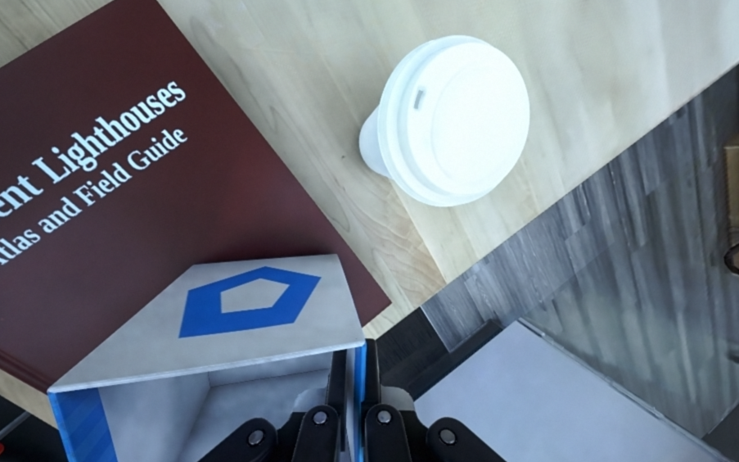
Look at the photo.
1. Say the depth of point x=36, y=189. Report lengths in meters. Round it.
Approx. 0.12 meters
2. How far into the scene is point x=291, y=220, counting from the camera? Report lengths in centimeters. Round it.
Approx. 17 centimeters
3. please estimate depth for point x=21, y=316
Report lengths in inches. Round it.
Approx. 5 inches
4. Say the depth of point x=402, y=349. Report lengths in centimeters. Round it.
Approx. 140 centimeters
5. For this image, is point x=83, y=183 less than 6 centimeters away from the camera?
No
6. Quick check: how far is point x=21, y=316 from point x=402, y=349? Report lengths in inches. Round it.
Approx. 57 inches
